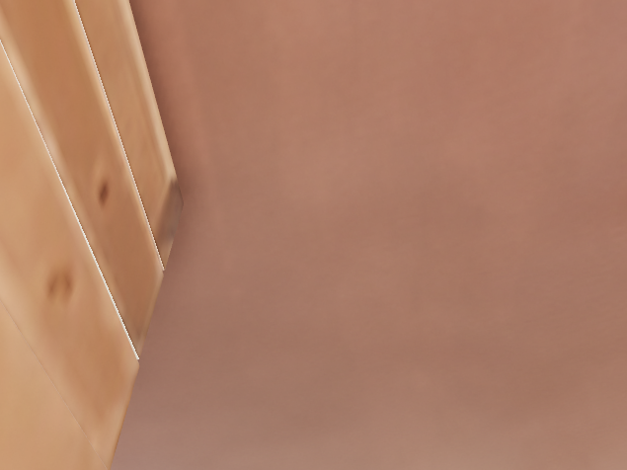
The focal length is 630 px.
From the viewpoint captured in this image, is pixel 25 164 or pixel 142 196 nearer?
pixel 25 164

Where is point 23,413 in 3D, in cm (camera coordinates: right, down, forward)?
(-2.5, 1.5, 5.8)

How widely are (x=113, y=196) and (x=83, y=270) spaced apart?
1.2 centimetres

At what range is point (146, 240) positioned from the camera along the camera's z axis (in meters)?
0.091

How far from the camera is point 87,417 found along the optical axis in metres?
0.073

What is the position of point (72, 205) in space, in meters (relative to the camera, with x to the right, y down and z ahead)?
(-0.025, -0.003, 0.068)

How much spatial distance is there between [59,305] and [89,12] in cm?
3.2

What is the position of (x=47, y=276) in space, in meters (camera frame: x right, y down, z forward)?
(-0.025, 0.004, 0.063)

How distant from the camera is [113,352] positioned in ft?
0.262

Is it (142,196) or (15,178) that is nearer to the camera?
(15,178)

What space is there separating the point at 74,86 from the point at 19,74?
0.011 meters

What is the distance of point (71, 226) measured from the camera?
68mm

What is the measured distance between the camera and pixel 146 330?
0.092 meters

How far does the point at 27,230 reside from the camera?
0.059m

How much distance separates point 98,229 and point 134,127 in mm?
17

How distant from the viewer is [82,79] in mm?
69

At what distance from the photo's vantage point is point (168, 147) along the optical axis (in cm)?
10.0

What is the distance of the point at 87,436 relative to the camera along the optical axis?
7.3cm

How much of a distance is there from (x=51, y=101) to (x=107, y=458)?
0.140 feet

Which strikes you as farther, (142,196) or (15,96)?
(142,196)
